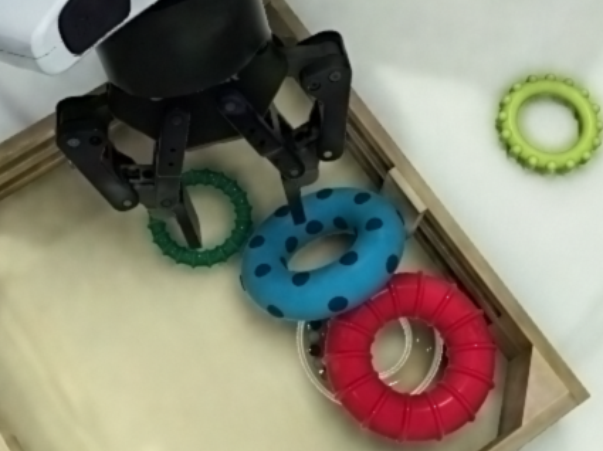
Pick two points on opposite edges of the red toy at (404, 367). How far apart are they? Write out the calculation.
Real span ≈ 9.3 cm
Opposite edges: (346, 409), (483, 312)
Apparent span = √((483 − 346)² + (409 − 312)²) = 168 px
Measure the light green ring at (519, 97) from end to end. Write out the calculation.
Real span ≈ 6.2 cm
Opposite edges: (509, 94), (590, 153)
Apparent span = √((590 − 509)² + (153 − 94)²) = 100 px
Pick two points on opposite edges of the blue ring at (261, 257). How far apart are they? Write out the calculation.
Real span ≈ 9.5 cm
Opposite edges: (247, 292), (401, 215)
Apparent span = √((401 − 247)² + (292 − 215)²) = 172 px
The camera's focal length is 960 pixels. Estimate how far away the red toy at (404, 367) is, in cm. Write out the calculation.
Depth = focal length × real span / apparent span = 960 × 9.3 / 168 = 53.1 cm
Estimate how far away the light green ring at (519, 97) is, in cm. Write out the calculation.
Depth = focal length × real span / apparent span = 960 × 6.2 / 100 = 59.5 cm
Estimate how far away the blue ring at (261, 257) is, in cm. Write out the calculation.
Depth = focal length × real span / apparent span = 960 × 9.5 / 172 = 53.0 cm
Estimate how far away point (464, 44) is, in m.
0.635
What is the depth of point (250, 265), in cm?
53.6
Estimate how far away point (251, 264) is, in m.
0.536
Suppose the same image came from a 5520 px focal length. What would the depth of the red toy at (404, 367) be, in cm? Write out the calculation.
Depth = focal length × real span / apparent span = 5520 × 9.3 / 168 = 305.6 cm
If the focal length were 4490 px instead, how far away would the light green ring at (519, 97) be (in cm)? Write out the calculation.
Depth = focal length × real span / apparent span = 4490 × 6.2 / 100 = 278.4 cm
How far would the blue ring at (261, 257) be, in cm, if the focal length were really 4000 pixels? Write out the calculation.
Depth = focal length × real span / apparent span = 4000 × 9.5 / 172 = 220.9 cm
